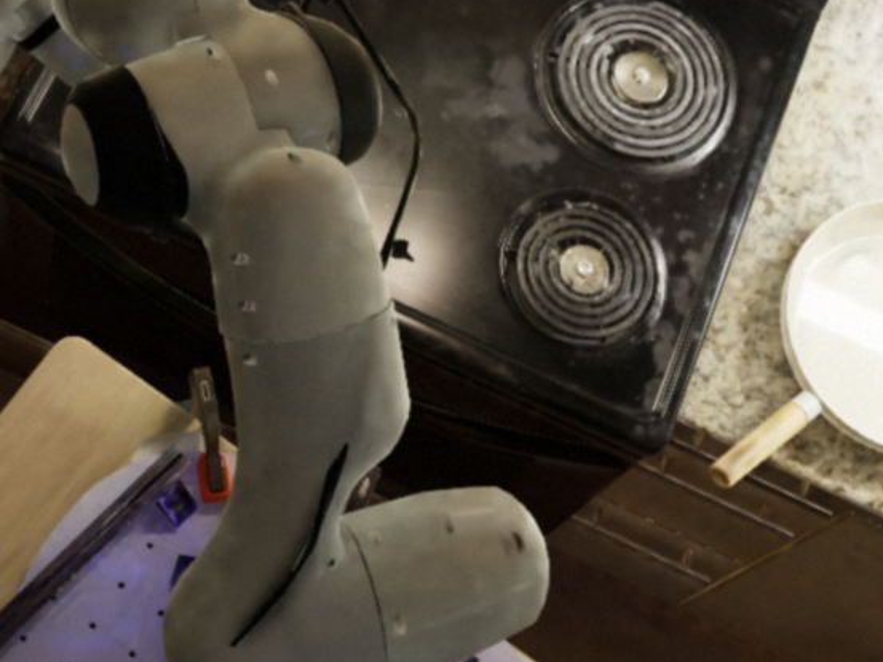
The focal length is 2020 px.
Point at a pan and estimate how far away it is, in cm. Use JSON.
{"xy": [867, 319], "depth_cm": 221.8}
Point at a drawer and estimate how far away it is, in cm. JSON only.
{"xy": [618, 530], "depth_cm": 263.2}
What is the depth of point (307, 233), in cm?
123.8
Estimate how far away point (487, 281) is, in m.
2.100
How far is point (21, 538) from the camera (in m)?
1.669
